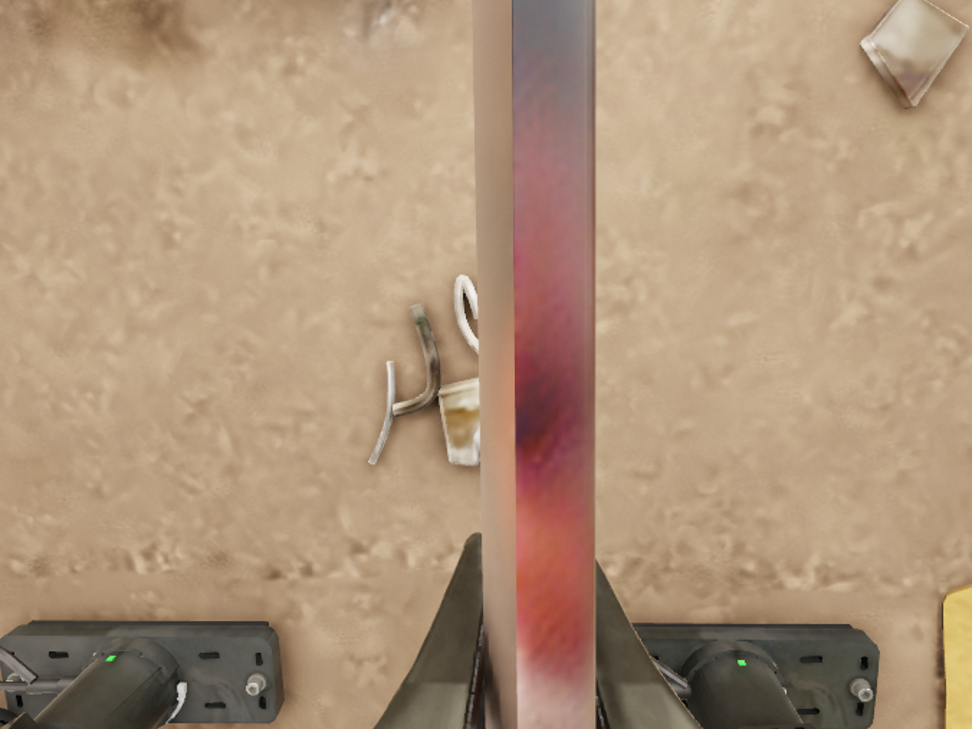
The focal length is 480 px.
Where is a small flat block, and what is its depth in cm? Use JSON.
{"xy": [908, 45], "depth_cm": 28.2}
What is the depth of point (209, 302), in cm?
32.2
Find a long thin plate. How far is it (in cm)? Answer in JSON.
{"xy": [529, 101], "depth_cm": 4.5}
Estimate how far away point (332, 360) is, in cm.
32.5
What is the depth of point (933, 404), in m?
0.317
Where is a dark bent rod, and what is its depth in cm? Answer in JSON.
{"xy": [404, 406], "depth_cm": 31.9}
